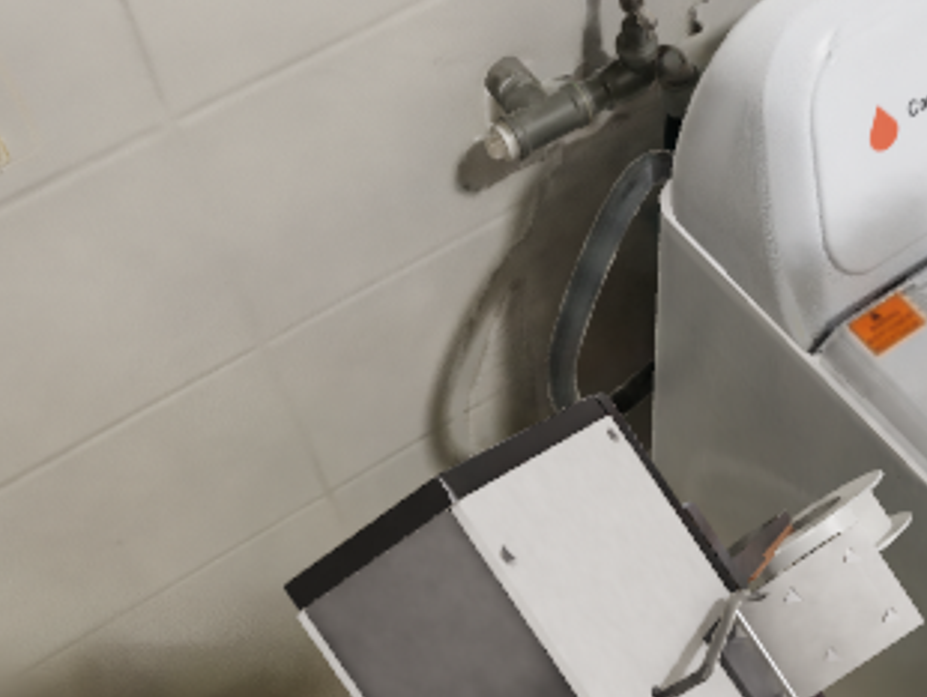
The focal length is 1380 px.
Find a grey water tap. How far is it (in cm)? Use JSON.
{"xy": [551, 118], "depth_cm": 83.2}
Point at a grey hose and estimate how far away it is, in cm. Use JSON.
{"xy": [584, 279], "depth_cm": 79.1}
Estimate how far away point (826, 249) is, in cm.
68.2
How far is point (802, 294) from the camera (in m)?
0.692
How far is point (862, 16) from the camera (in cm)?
64.3
